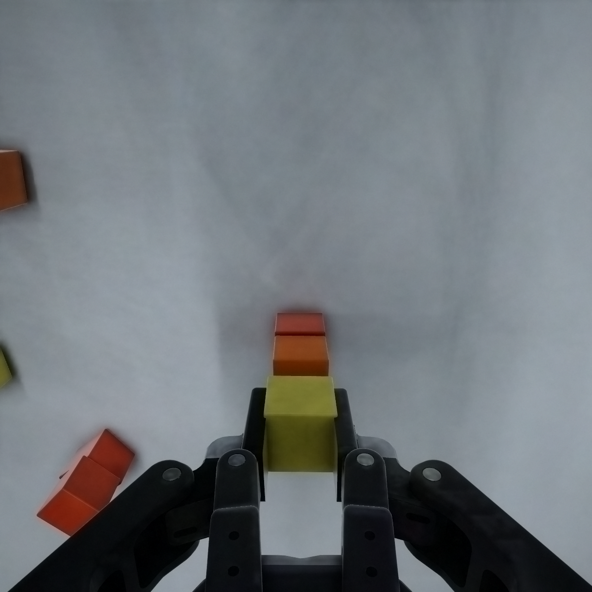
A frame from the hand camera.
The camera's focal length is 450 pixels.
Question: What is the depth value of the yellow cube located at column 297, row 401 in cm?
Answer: The estimated depth of the yellow cube located at column 297, row 401 from the camera is 16.2 centimeters.

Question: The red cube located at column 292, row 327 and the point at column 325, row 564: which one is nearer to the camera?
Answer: In this photo, of the red cube located at column 292, row 327 and the point at column 325, row 564, the one closer to the camera is the point at column 325, row 564.

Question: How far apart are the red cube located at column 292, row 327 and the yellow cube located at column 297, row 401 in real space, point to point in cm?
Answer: The Euclidean distance from the red cube located at column 292, row 327 to the yellow cube located at column 297, row 401 measures 7.4 centimeters.

